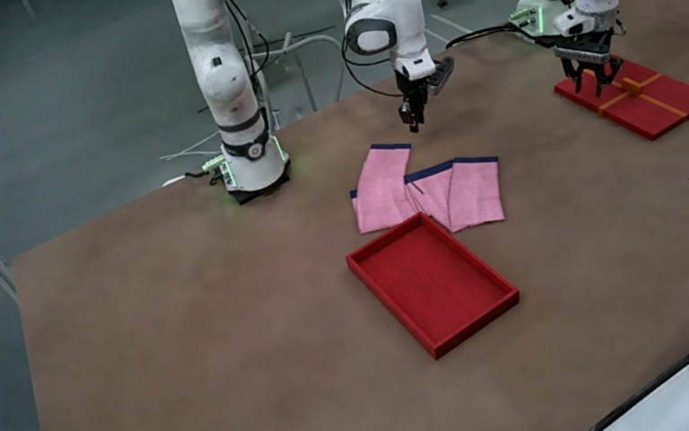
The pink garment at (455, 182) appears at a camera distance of 4.8 feet.
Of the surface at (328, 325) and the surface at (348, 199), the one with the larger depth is the surface at (348, 199).
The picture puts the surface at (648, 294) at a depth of 3.8 feet.
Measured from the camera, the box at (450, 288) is 4.1 feet away.
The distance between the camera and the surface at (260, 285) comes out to 4.5 feet.
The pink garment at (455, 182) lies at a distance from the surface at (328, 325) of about 1.6 feet.
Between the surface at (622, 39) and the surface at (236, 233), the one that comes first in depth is the surface at (236, 233).
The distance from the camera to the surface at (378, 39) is 4.3 feet.
